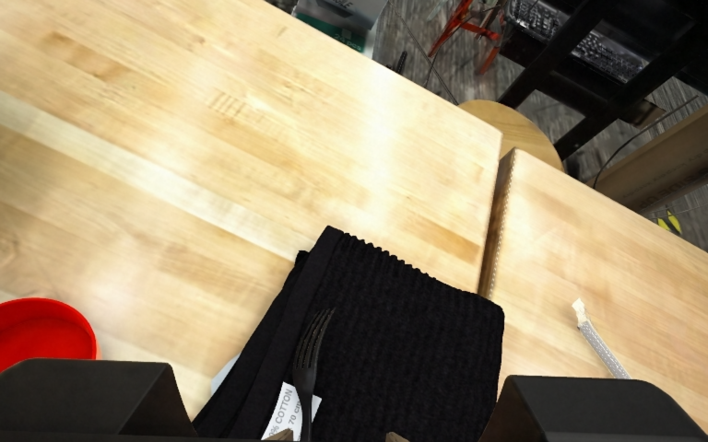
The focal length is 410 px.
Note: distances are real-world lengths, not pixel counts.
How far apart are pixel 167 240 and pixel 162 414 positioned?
0.962 ft

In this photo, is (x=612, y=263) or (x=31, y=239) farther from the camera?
(x=612, y=263)

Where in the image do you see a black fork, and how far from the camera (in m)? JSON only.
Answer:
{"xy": [307, 379], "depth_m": 0.254}

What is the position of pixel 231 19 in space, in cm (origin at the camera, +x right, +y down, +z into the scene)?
(-13.4, -22.2, 44.8)

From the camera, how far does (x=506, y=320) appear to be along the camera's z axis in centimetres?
38.7

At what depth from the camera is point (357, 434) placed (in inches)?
10.47

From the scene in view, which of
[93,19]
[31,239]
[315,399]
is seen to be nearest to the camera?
[315,399]

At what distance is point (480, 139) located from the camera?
497 millimetres

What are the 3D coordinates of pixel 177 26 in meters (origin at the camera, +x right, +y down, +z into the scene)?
(-0.181, -0.200, 0.417)

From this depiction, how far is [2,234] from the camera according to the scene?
11.04 inches

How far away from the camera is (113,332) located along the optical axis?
0.906 ft

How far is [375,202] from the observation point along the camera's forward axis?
40.0 cm

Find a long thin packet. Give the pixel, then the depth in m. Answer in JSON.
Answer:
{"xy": [589, 337], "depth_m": 0.397}

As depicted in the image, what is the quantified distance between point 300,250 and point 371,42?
153.5 cm

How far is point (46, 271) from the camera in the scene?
10.99 inches

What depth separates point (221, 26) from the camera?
438mm

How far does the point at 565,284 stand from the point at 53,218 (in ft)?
1.539

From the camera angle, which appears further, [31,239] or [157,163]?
[157,163]

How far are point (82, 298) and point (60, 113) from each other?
0.161 metres
